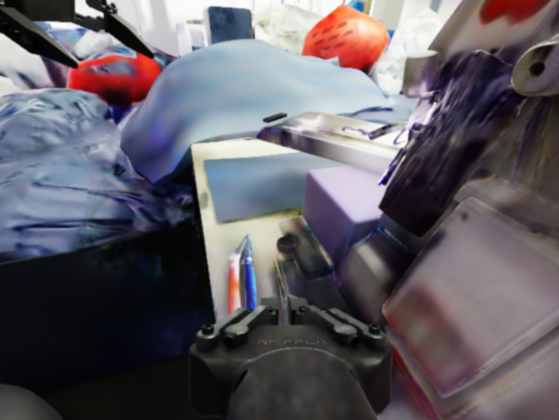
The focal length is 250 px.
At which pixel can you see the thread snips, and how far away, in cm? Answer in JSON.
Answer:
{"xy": [249, 269], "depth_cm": 25.3}

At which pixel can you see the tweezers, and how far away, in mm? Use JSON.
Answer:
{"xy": [284, 293], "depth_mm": 226}

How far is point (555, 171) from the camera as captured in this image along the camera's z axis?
0.122 metres

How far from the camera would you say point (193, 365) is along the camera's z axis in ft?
0.335

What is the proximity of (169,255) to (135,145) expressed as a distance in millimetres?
339

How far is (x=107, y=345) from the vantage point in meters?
0.759

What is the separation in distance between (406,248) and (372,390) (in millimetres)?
121

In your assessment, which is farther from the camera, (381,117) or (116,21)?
(381,117)

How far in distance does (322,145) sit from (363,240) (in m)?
0.144

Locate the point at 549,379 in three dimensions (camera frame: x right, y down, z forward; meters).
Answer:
(0.134, 0.084, 0.115)

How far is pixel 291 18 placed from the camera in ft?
4.371

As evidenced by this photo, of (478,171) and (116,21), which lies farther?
(116,21)

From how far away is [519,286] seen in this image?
0.114 meters

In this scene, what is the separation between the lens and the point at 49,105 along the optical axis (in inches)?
36.66

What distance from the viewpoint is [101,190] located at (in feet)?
2.295

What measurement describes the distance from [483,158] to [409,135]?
2.79 inches

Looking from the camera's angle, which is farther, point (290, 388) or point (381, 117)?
point (381, 117)

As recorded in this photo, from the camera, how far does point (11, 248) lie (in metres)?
0.534

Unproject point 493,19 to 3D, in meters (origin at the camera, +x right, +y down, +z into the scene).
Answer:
(0.122, -0.107, 0.152)
